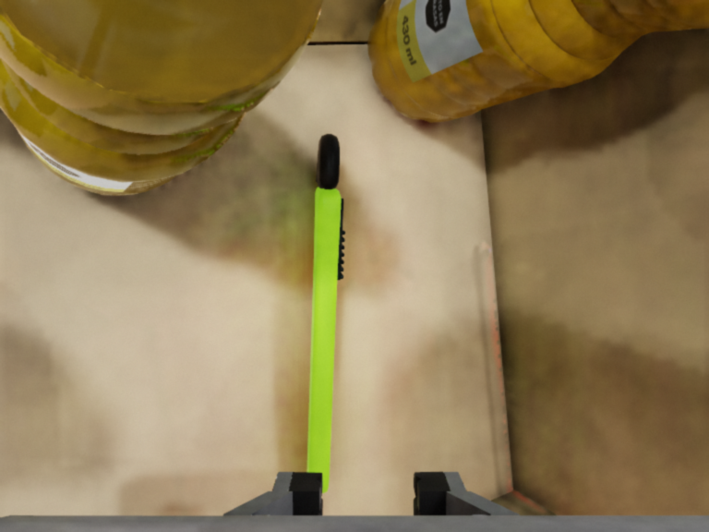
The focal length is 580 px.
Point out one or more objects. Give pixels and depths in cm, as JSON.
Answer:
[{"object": "green box cutter", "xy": [325, 279], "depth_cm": 22.9}]

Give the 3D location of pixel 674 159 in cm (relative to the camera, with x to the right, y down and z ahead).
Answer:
(11.2, -3.7, 20.5)

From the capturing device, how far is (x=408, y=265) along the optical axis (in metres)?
0.278

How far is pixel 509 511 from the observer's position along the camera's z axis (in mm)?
161

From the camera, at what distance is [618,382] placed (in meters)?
0.241

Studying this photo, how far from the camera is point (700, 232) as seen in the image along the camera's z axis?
20.1 centimetres

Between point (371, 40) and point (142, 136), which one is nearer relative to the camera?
point (142, 136)

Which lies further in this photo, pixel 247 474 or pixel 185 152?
pixel 247 474

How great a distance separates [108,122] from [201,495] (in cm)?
19.4

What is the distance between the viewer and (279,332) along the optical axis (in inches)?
9.97

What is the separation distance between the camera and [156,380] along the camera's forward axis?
0.233 metres

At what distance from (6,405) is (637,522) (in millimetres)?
207

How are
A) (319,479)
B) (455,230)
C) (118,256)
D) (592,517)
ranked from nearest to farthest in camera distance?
(592,517)
(319,479)
(118,256)
(455,230)

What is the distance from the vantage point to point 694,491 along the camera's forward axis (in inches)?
8.52

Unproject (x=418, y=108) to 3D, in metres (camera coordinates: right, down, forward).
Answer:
(0.028, -0.068, 0.253)

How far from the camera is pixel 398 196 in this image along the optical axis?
0.274 metres

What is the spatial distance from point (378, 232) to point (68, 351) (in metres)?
0.138

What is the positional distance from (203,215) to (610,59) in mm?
160
